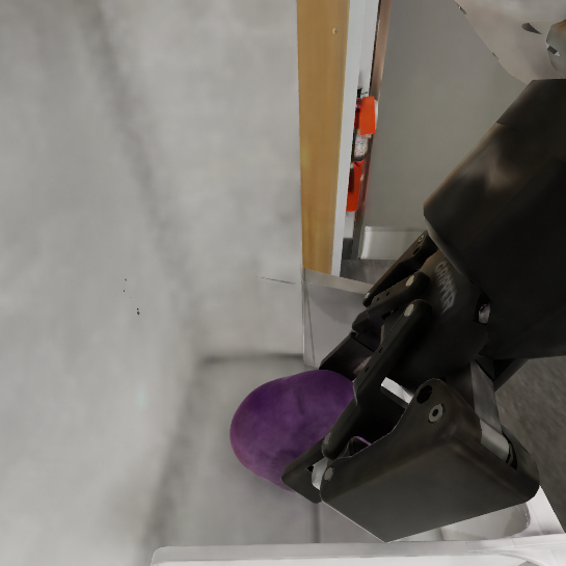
what's the real distance the surface at (237,245) to the surface at (200,561)
(a) 16.7 centimeters (b) 53.2 centimeters (c) 95.0 centimeters (d) 29.8 centimeters
(a) 16.7 centimeters
Please compare the surface at (200,561) and the surface at (524,399) and say which is nearer to the camera.
(a) the surface at (524,399) (b) the surface at (200,561)
(b) the surface at (200,561)
What's farther from the viewpoint: the surface at (486,243) or the surface at (200,111)?
(a) the surface at (200,111) (b) the surface at (486,243)
(a) the surface at (200,111)
i need the depth for the surface at (195,559)
(a) 10.6 centimeters (b) 19.6 centimeters (c) 36.3 centimeters
(a) 10.6 centimeters
